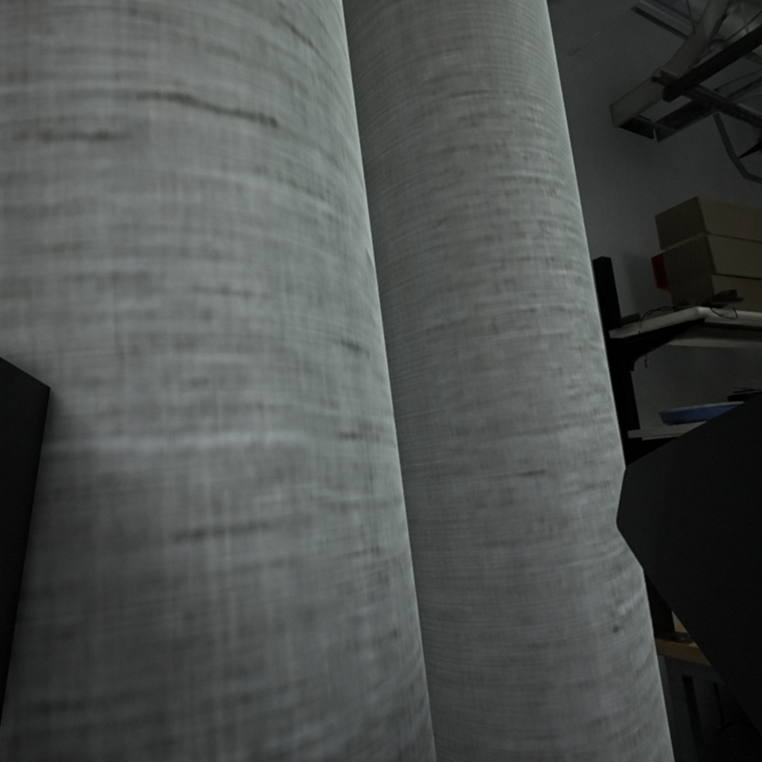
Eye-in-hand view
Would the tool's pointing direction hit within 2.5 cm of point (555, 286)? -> No
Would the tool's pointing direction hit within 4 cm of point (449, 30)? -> No
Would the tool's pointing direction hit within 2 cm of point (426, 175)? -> No
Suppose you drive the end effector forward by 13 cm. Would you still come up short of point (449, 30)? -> No
